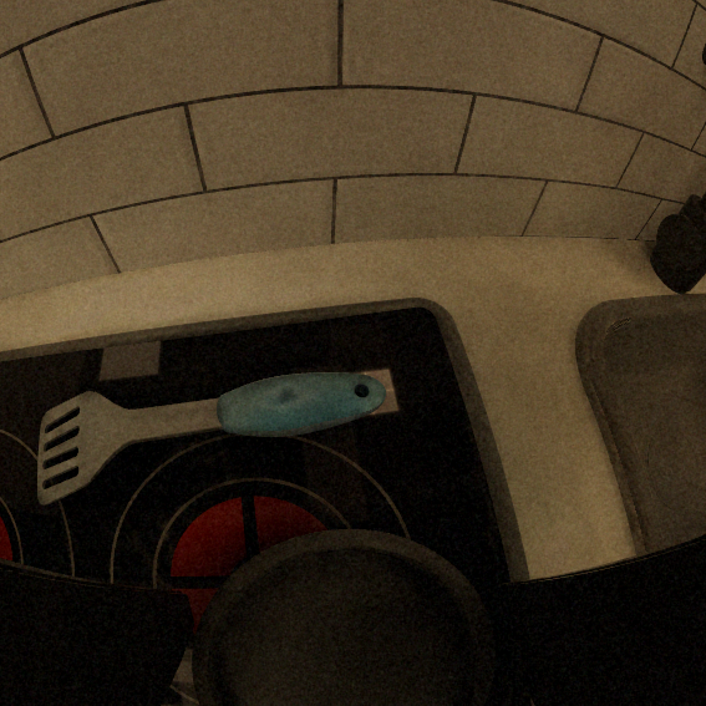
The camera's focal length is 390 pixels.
### Exercise: find the lateral displacement from the fingertips to the spatula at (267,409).
0.8 inches left.

### Relative to the gripper, where exactly is the point at (313,117): left/right, above/below, ahead/behind?
0.3 inches left, 5.3 inches up and 2.1 inches forward, gripper frame.

### How should the TCP move vertically in its camera image, up or down, to point straight at the spatula?
Up, in its own frame.

### How far is the point at (365,217) from the end effector fingertips?
Distance is 5.7 inches.

### How far is the spatula in front of your fingers, counting only the gripper's forward direction?
Still 1.6 inches.

